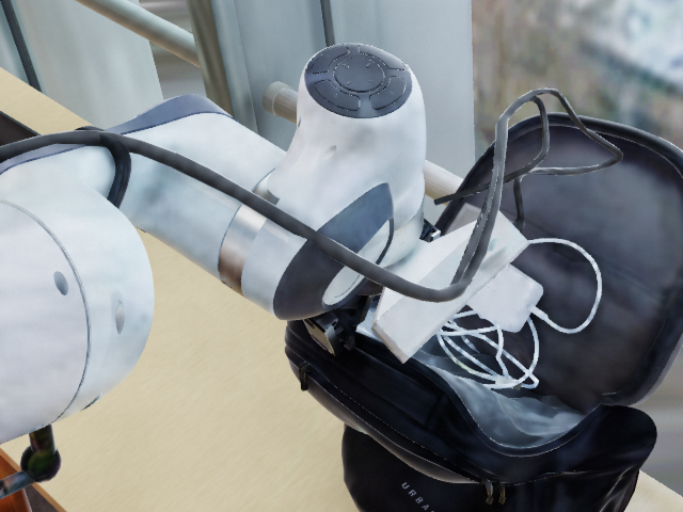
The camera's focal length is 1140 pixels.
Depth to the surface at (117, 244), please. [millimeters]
533 millimetres

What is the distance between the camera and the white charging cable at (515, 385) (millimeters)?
1125 millimetres

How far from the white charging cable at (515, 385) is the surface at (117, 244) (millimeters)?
666 millimetres

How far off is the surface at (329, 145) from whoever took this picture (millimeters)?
705 millimetres

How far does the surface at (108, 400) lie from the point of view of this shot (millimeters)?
1408 millimetres

